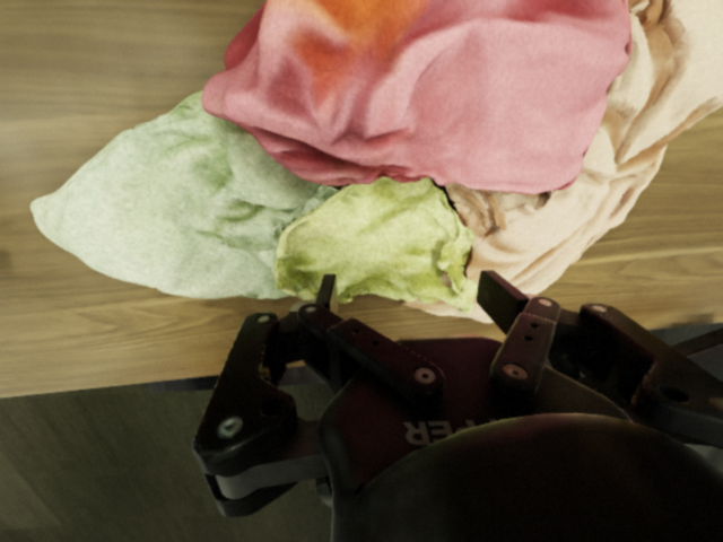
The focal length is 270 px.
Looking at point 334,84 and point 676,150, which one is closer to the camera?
point 334,84

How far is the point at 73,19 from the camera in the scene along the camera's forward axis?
19.6 centimetres

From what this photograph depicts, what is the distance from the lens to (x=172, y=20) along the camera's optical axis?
199 millimetres

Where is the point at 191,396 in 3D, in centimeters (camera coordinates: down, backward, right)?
(58.3, -123.9, -78.7)

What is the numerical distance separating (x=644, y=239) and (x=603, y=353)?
0.286m

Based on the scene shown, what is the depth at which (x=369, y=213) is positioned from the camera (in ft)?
0.757

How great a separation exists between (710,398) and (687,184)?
34.0 centimetres

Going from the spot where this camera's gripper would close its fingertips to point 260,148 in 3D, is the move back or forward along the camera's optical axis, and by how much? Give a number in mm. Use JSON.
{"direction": "forward", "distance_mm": 33}

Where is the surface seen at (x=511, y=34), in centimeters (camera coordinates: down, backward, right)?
(-13.5, -15.3, 8.6)

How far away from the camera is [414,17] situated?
13.4 centimetres

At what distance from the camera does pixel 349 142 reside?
0.150m

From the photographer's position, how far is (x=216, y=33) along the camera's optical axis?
204 mm

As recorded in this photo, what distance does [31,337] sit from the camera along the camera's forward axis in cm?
29.6

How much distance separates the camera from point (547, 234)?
0.748 ft

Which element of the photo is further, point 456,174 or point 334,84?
point 456,174

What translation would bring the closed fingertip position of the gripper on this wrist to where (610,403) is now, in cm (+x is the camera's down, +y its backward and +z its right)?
(3.2, 10.0, 4.0)

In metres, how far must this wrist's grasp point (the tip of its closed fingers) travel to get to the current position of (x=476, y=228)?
0.109

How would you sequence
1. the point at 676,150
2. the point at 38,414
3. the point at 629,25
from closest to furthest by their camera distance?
the point at 629,25 → the point at 676,150 → the point at 38,414

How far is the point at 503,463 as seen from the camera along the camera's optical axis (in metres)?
0.035

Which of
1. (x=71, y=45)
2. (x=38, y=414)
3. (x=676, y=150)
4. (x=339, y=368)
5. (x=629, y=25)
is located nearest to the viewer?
(x=339, y=368)

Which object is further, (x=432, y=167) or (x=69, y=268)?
(x=69, y=268)

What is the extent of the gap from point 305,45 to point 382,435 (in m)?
0.152

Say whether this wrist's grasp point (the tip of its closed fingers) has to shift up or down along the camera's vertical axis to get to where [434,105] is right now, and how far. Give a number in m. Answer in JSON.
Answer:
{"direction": "up", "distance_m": 0.102}

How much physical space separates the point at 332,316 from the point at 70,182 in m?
0.255

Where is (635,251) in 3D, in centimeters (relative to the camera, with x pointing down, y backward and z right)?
(-2.2, -30.1, 30.8)

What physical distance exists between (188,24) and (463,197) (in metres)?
0.250

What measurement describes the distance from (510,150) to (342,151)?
0.394 feet
